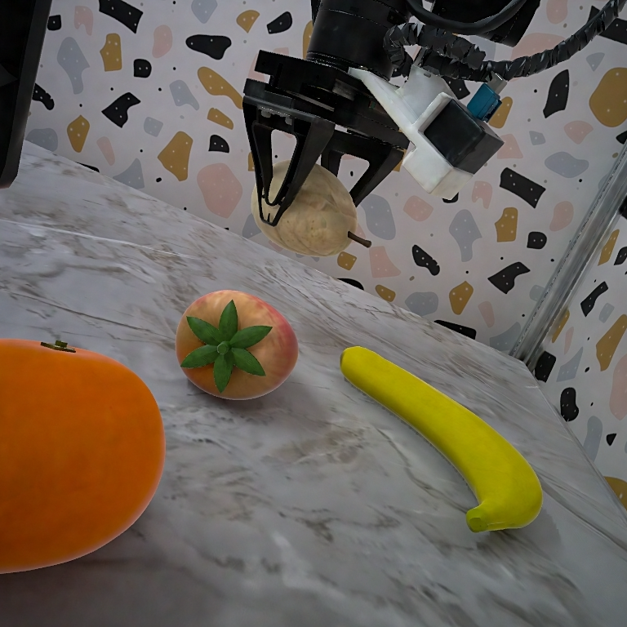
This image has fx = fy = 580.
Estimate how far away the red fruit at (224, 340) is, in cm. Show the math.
Real span: about 5.8 cm
Opposite edges: (180, 319), (290, 373)
Span in the image = sqrt((290 - 180)^2 + (373 - 319)^2) = 123 px
Distance from the camera = focal length * real span / span in the image = 580 * 5.8 / 123 = 27.3 cm
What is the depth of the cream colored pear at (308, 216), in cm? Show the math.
Real span: about 6.4 cm
Opposite edges: (262, 232), (353, 201)
Span in the image = sqrt((353 - 262)^2 + (232 - 201)^2) = 96 px
Distance from the camera = focal length * real span / span in the image = 580 * 6.4 / 96 = 38.7 cm
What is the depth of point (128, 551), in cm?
17.6
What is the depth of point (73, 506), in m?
0.135
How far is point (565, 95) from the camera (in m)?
0.639
